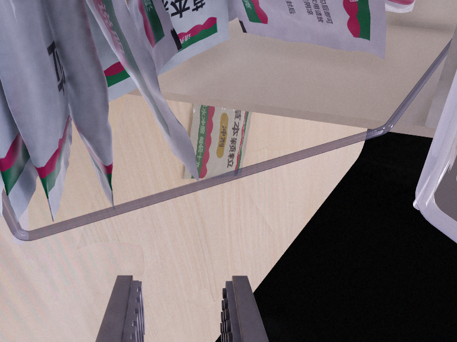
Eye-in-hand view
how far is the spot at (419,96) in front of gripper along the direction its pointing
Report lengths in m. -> 0.029 m.
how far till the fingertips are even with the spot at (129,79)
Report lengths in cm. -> Roughly 3.9 cm ahead of the tips.
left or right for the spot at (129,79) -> Left, no doubt.
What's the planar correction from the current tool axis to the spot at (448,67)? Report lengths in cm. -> Go 6.6 cm to the right and 7.4 cm up.
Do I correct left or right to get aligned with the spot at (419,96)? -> The spot at (419,96)? right.
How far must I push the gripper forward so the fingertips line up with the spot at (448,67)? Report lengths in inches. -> Roughly 0.4 in ahead of the tips.
